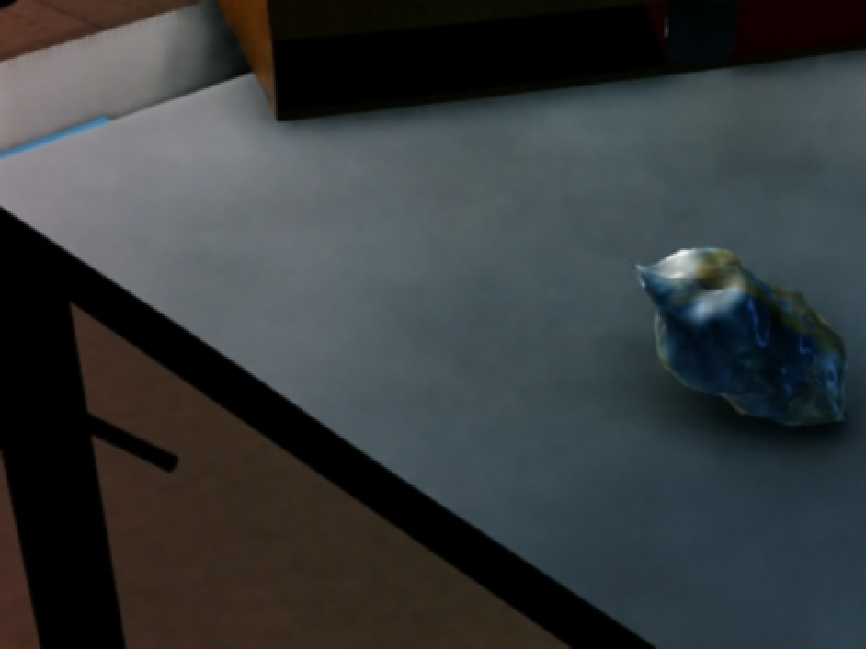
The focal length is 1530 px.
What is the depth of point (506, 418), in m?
0.44
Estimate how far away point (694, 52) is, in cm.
40.2
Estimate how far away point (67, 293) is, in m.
0.53
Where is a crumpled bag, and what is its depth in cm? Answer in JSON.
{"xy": [740, 350], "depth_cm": 41.6}
